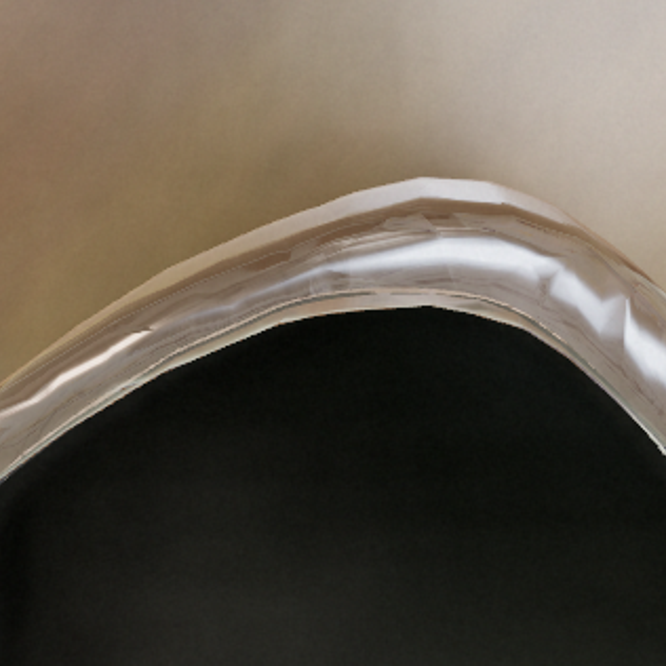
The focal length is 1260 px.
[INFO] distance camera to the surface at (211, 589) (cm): 9.8
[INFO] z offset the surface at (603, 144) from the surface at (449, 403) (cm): 2.9
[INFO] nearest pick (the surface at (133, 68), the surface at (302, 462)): surface at (302, 462)
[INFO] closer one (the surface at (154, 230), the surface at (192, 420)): surface at (192, 420)
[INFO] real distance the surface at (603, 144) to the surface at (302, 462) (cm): 4.8
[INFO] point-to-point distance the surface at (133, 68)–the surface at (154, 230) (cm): 1.6
